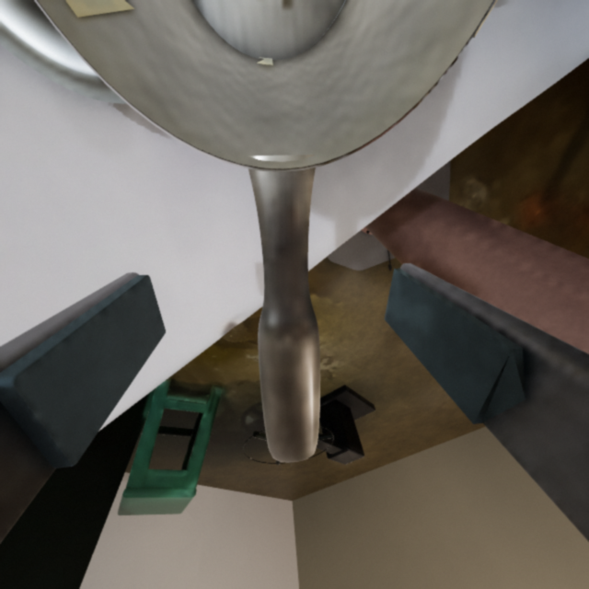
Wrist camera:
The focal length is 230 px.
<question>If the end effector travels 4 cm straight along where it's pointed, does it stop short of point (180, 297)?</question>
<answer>Yes</answer>
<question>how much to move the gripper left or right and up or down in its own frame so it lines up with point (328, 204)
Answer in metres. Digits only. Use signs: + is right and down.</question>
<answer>(0.031, -0.025)</answer>
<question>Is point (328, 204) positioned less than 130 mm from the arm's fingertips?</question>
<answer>Yes</answer>
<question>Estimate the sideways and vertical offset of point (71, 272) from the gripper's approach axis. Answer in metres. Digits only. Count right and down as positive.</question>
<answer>(-0.120, 0.012)</answer>
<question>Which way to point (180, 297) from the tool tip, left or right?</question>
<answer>left</answer>
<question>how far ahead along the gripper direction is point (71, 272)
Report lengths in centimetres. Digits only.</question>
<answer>7.0</answer>
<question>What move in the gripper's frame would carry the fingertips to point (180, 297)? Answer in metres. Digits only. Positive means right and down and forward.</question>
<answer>(-0.064, 0.034, 0.075)</answer>
